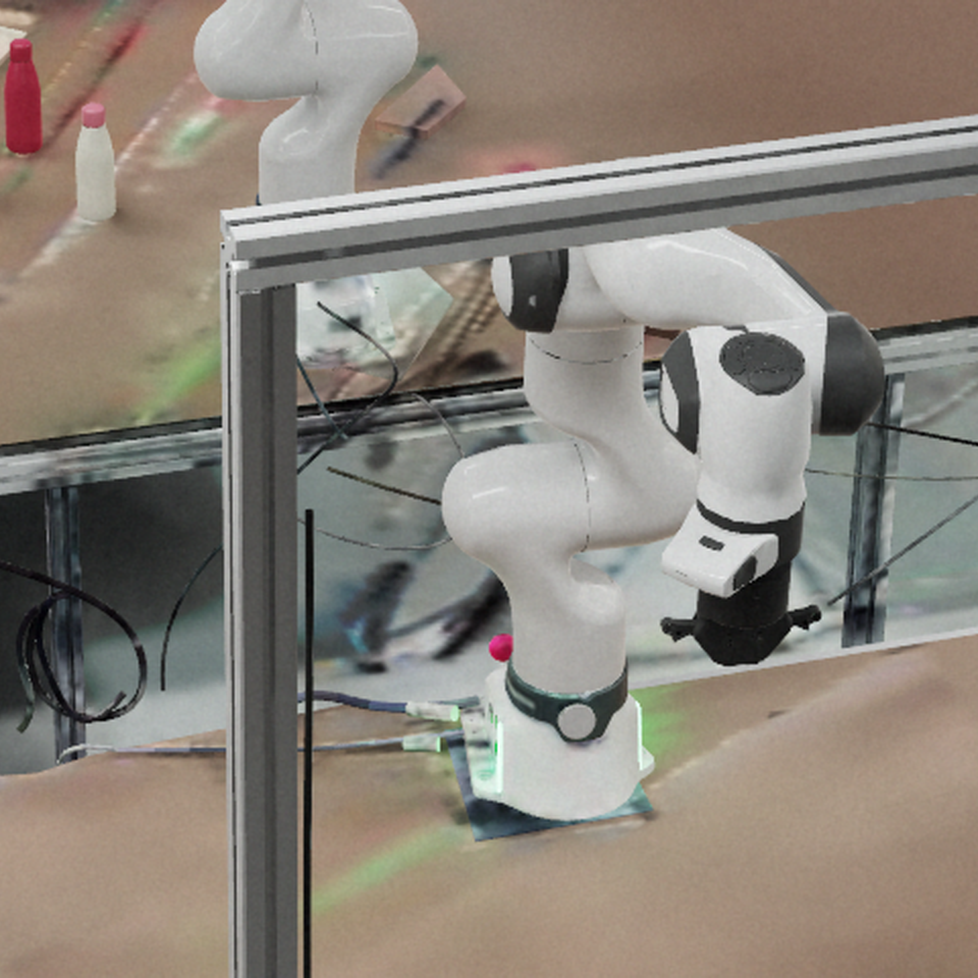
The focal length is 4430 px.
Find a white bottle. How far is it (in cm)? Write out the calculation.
Pixel: (96, 143)
Edge pixels: (92, 104), (97, 221)
Apparent size = √((97 − 92)² + (221 − 104)²) = 117 px
True size ≈ 14.9 cm
Depth = focal length × true size / apparent size = 4430 × 14.9 / 117 = 564.2 cm
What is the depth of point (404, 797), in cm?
439.4
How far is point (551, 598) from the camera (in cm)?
423.9
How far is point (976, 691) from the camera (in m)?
4.58
